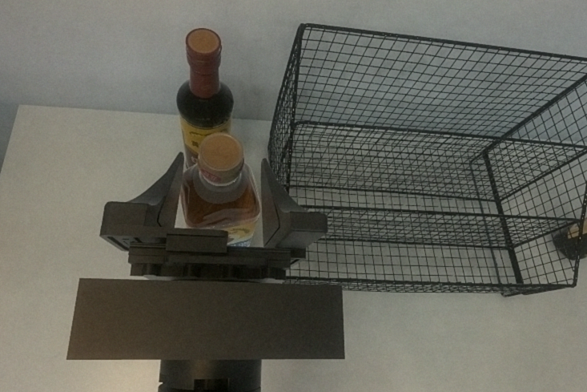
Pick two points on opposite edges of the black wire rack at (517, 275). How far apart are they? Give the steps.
Real size ≈ 28.1 cm
Edges: (416, 292), (446, 39)
Size in pixels = √((446 − 416)² + (292 − 39)²) = 255 px
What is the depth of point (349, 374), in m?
0.47
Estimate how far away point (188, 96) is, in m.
0.38
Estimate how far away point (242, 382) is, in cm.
18.6
